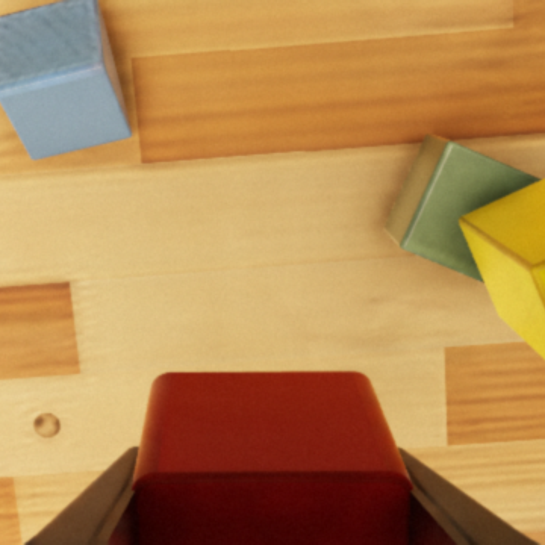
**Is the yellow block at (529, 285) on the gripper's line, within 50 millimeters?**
No

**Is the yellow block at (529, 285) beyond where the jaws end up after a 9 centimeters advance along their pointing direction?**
No

